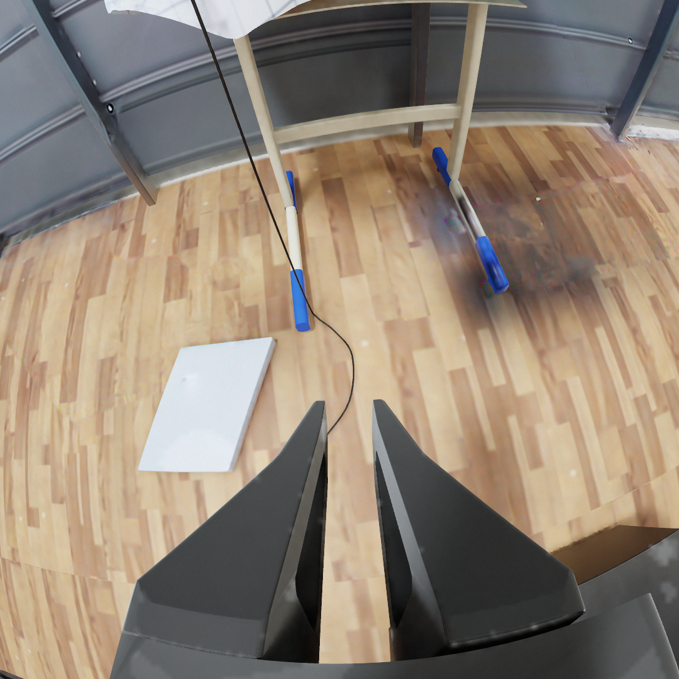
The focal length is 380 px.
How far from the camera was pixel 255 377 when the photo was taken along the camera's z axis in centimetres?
82.1

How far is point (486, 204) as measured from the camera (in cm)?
97.9

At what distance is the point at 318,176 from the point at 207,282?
0.467 metres

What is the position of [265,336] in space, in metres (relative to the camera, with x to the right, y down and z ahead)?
(-0.178, -0.007, 0.893)

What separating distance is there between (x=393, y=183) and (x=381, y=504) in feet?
3.551

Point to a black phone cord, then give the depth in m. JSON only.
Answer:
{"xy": [259, 182], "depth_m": 0.482}

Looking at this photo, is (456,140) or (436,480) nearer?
(436,480)

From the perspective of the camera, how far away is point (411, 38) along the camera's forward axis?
0.768 metres

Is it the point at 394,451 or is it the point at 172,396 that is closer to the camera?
the point at 394,451

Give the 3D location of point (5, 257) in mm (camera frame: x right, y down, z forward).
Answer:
(-1471, -332, 1161)

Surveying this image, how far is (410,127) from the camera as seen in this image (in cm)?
105.2

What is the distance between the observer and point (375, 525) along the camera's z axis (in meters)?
0.711

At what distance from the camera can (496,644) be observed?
0.036 metres

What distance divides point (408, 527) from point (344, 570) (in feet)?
2.534

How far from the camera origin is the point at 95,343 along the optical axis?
94.0cm

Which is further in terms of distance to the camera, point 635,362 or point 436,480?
point 635,362

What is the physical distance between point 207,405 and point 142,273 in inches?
19.49

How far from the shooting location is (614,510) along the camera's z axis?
642mm

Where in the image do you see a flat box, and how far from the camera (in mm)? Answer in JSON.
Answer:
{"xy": [182, 435], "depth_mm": 786}
